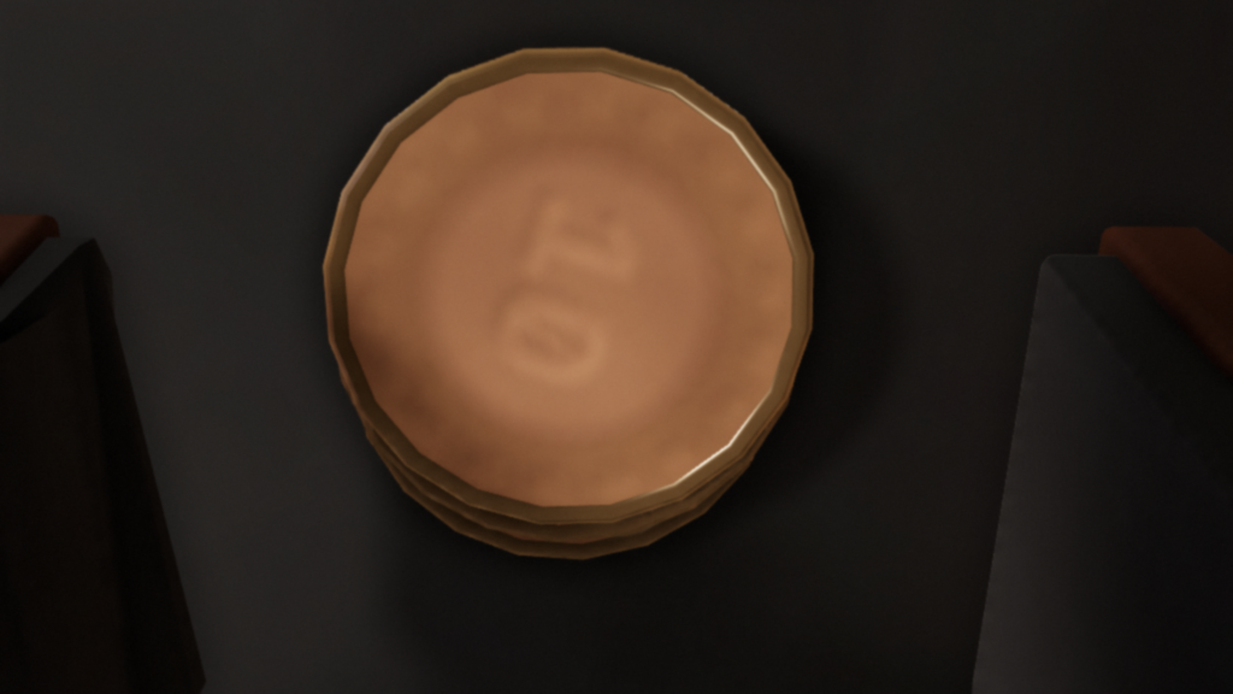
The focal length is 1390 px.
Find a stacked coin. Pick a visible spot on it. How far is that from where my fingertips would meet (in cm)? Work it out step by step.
Where the fingertips would meet: pixel (582, 488), depth ~ 6.6 cm
Stacked coin: pixel (579, 310), depth ~ 7.5 cm
Forward = object depth - fingertip depth = 7.5 - 6.6 = 0.9 cm
Right of the fingertips ~ 0.0 cm
Down from the fingertips ~ -0.9 cm
Distance = sqrt(forward**2 + right**2 + down**2) = sqrt(0.9**2 + 0.0**2 + (-0.9)**2) = 1.3 cm
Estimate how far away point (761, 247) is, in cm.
7.4
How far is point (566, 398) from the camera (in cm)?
7.6
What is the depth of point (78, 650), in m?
0.06
